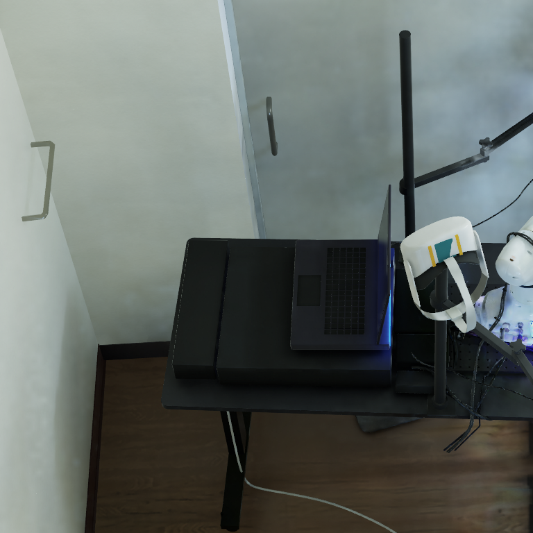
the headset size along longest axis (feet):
0.9
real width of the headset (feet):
0.7
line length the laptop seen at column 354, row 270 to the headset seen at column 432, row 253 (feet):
2.5
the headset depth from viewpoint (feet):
11.9
